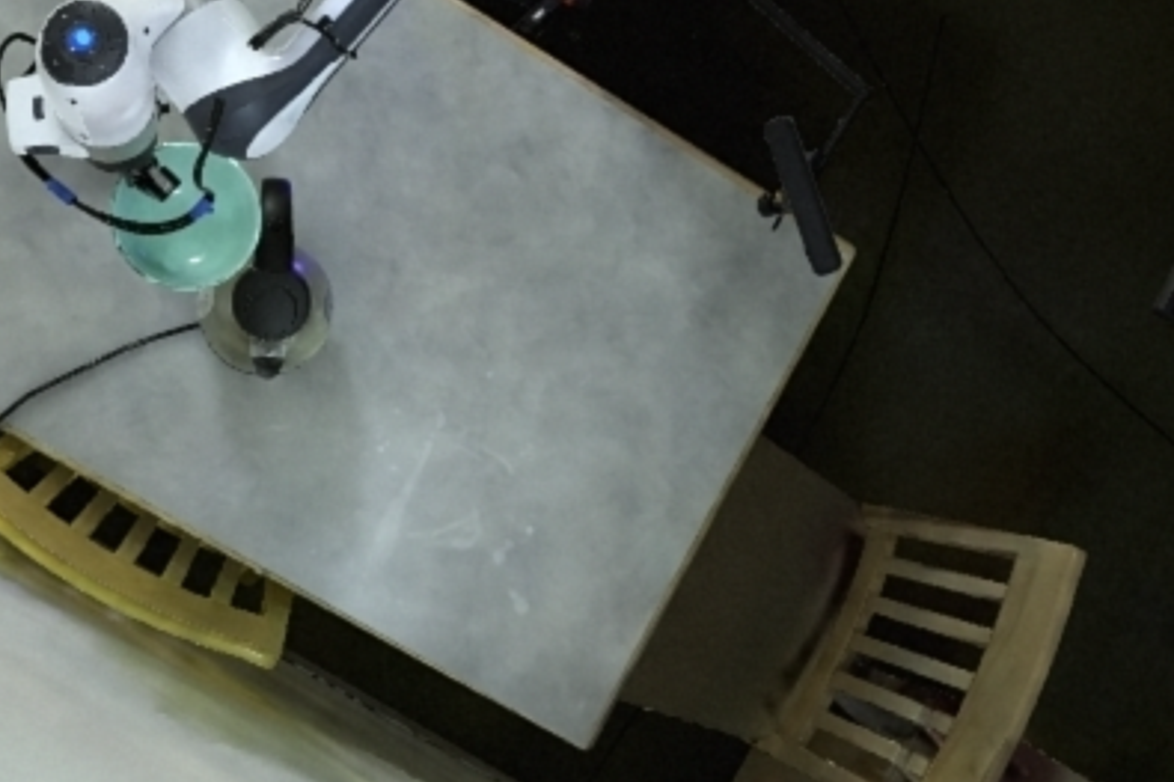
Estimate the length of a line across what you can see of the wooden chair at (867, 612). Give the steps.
Physical span ≈ 41.3 cm
Edge pixels: (796, 770), (913, 511)
Apparent span = sqrt((913 - 796)^2 + (770 - 511)^2) = 284 px
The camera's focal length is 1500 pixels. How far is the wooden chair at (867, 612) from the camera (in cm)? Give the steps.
Distance from the camera = focal length * physical span / apparent span = 1500 * 41.3 / 284 = 218.1 cm
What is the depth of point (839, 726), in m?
2.145
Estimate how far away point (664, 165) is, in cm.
195.4
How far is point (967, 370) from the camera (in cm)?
284.1
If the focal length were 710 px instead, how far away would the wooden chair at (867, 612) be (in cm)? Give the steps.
Distance from the camera = focal length * physical span / apparent span = 710 * 41.3 / 284 = 103.2 cm
